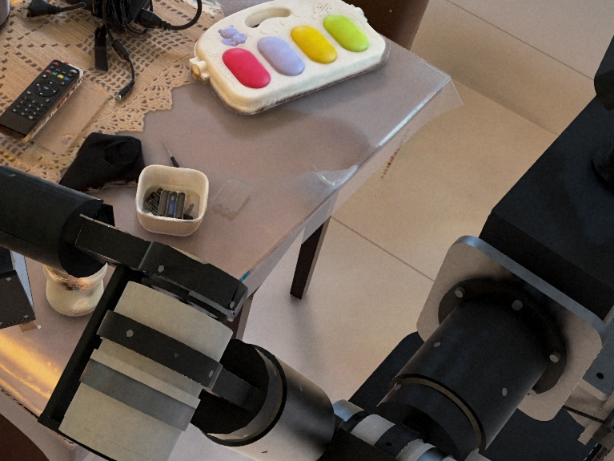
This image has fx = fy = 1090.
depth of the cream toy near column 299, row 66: 1.54 metres.
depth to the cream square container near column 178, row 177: 1.38 metres.
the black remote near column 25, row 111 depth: 1.39 metres.
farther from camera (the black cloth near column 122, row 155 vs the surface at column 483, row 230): The black cloth near column 122, row 155.
